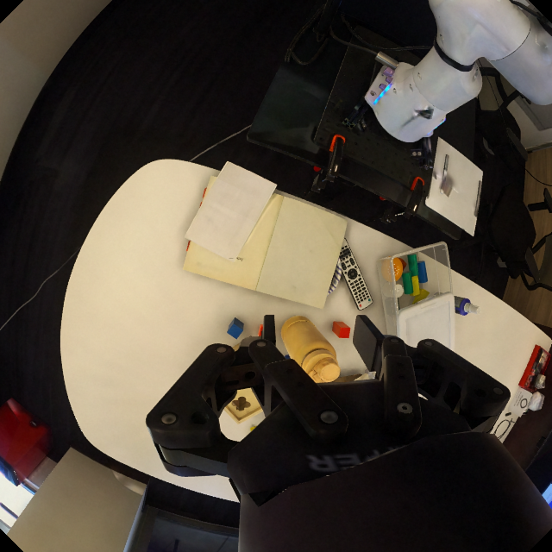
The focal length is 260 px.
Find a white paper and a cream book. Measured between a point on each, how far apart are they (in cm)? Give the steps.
White paper: at (233, 222), depth ≈ 59.9 cm
Cream book: at (293, 239), depth ≈ 61.8 cm
Gap in the image plane ≈ 14.9 cm
Depth gap = 61.8 - 59.9 = 1.9 cm
Total distance = sqrt(gap in the image plane^2 + depth gap^2) = sqrt(14.9^2 + 1.9^2) = 15.0 cm
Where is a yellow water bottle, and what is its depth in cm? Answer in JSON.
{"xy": [297, 328], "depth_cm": 59.4}
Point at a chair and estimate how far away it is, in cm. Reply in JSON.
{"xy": [514, 218], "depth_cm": 107.2}
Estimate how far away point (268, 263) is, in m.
0.619
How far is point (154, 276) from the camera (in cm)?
63.2
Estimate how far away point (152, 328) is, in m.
0.645
